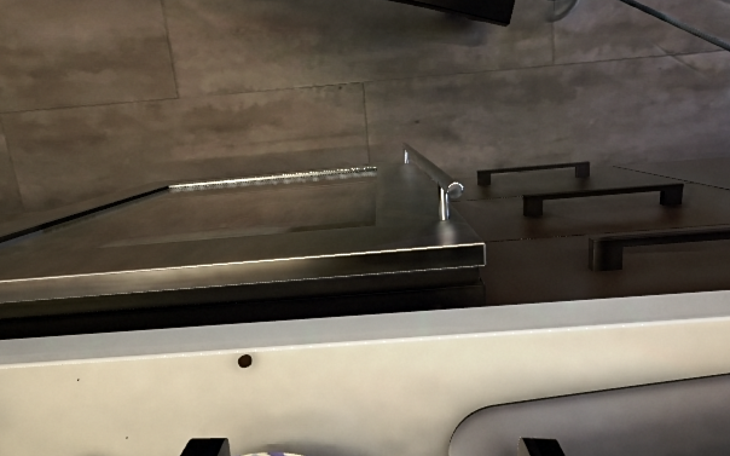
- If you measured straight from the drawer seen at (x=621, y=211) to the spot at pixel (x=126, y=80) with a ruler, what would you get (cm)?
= 110.6
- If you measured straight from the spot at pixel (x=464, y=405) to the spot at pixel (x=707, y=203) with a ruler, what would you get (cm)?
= 51.2
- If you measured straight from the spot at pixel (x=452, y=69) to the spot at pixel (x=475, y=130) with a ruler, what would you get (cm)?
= 15.6
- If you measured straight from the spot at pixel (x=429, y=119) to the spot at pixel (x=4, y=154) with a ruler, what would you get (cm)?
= 108.8
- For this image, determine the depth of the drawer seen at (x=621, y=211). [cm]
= 58.4
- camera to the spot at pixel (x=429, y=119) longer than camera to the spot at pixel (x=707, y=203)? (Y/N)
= Y
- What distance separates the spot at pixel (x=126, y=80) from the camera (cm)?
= 107.8
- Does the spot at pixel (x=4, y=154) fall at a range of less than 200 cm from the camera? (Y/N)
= Y
